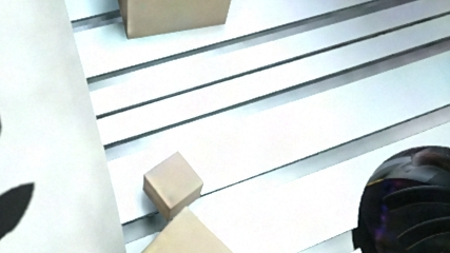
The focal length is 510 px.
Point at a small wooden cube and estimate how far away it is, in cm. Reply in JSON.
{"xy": [176, 190], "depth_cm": 22.3}
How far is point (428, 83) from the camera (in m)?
0.29
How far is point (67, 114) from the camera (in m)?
0.26
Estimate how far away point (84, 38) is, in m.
0.29
